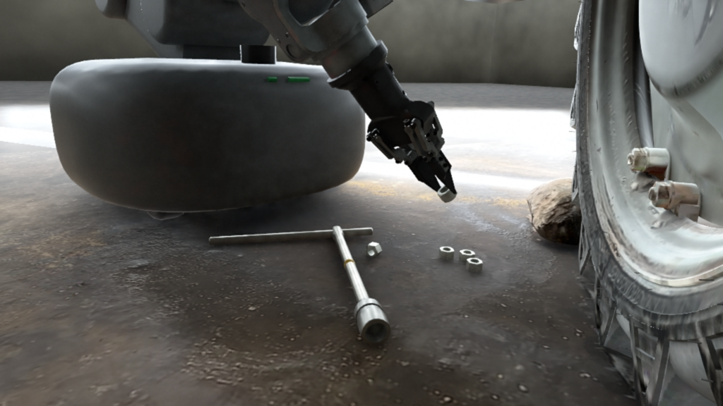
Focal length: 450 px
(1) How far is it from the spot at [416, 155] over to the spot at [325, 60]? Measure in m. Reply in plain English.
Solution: A string stretched from the spot at [416, 155] to the spot at [325, 60] would measure 0.160 m.
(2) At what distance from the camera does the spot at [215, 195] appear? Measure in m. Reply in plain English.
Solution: In this image, the depth of the spot at [215, 195] is roughly 0.681 m.
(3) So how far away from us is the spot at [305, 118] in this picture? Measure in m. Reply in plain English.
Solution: From where the picture was taken, the spot at [305, 118] is about 0.739 m away.
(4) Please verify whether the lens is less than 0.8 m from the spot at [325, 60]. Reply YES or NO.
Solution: YES
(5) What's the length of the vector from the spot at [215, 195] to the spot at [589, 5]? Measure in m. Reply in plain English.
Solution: The actual distance between the spot at [215, 195] and the spot at [589, 5] is close to 0.647 m.
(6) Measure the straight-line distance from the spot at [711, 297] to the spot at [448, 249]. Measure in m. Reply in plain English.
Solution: In the real scene, the spot at [711, 297] and the spot at [448, 249] are separated by 0.421 m, point to point.
